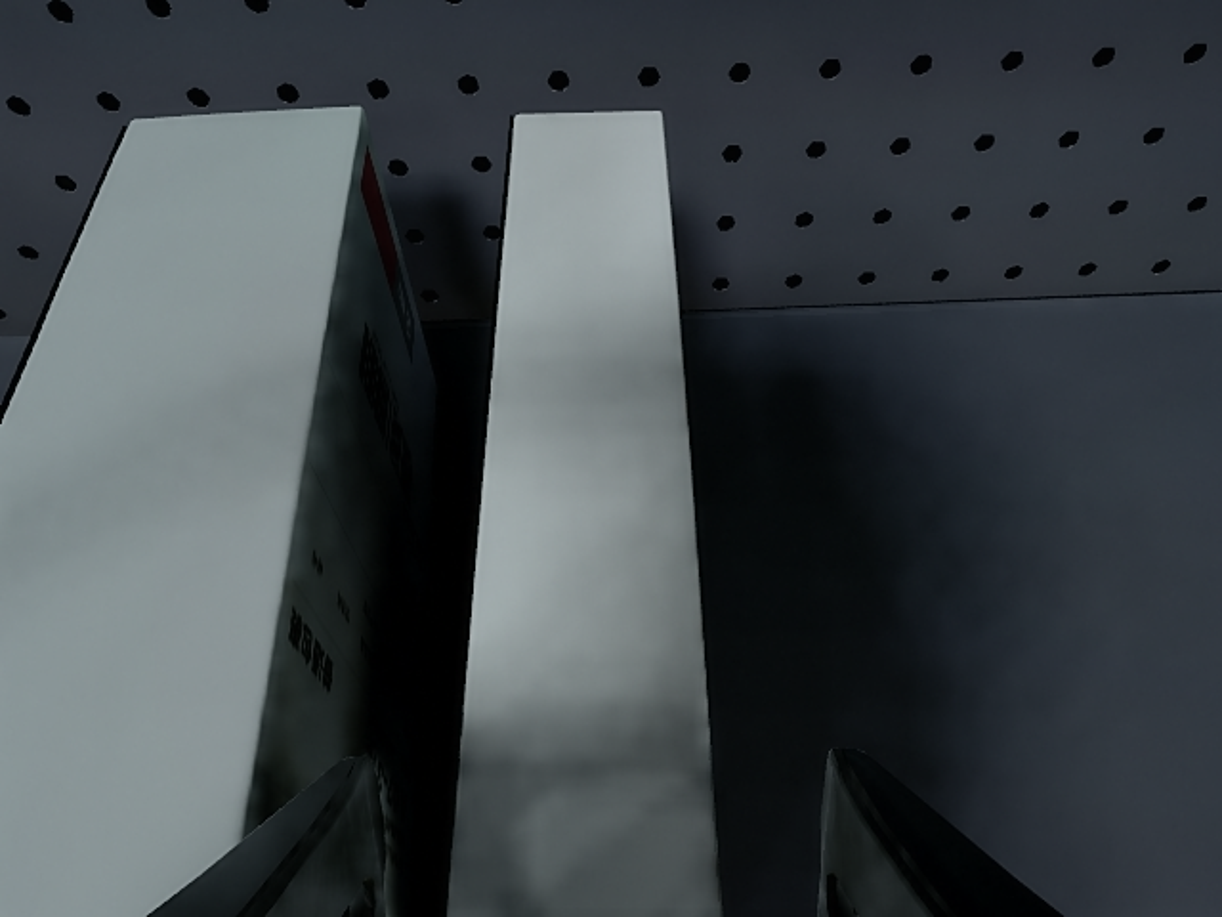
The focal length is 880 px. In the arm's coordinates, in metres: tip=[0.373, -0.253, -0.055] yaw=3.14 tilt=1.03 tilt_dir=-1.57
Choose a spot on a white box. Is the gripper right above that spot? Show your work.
White box: at (571, 352)
Where the gripper would land: (598, 829)
Gap right in the picture ~ -0.003 m
Gap up in the picture ~ 0.074 m
Picture right, in the arm's axes = (cos(yaw), sin(yaw)) = (cos(3.14), sin(3.14)) = (-1.000, 0.002)
Picture up, in the arm's axes = (-sin(yaw), cos(yaw)) = (-0.002, -1.000)
Move = gap right * picture right + gap up * picture up = -0.003 * (-1.000, 0.002) + 0.074 * (-0.002, -1.000) = (0.003, -0.074) m
Target = tip + move = (0.373, -0.253) + (0.003, -0.074) = (0.376, -0.327) m
Distance to move = sqrt(0.003**2 + (-0.074)**2) = 0.074 m
Lined up (within 0.02 m)? 0.074 >= 0.02, so no
